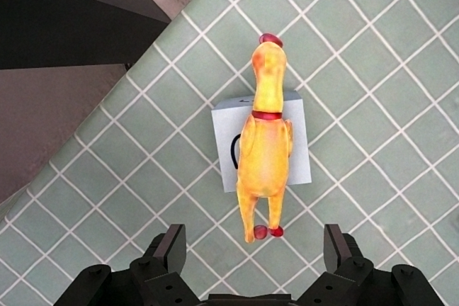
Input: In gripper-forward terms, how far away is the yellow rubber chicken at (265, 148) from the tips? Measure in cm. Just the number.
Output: 5.1
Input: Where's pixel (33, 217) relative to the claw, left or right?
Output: left
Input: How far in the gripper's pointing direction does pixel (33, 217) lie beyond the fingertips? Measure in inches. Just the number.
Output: 6.3
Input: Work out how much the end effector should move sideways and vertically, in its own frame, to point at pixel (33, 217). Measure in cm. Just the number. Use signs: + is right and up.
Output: (-22.6, -5.9)
